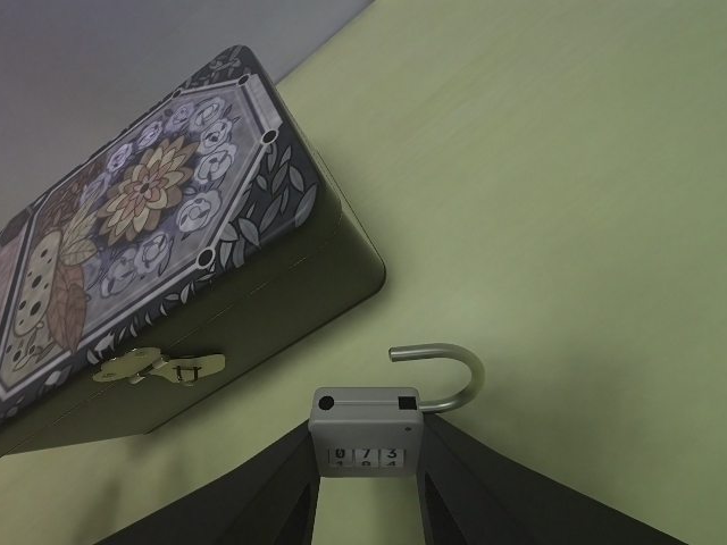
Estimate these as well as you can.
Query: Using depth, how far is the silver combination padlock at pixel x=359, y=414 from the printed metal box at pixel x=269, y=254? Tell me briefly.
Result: Close to 48 millimetres.
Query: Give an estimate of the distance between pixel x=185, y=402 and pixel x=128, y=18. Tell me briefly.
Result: Around 248 millimetres, point to point.
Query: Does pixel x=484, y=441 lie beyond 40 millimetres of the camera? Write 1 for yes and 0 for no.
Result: 1
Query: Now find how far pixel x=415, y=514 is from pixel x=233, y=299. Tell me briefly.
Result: Roughly 99 millimetres.
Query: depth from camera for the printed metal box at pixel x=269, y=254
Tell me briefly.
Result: Estimated at 78 millimetres.
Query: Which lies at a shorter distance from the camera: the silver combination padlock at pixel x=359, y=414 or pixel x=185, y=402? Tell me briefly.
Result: The silver combination padlock at pixel x=359, y=414, I think.
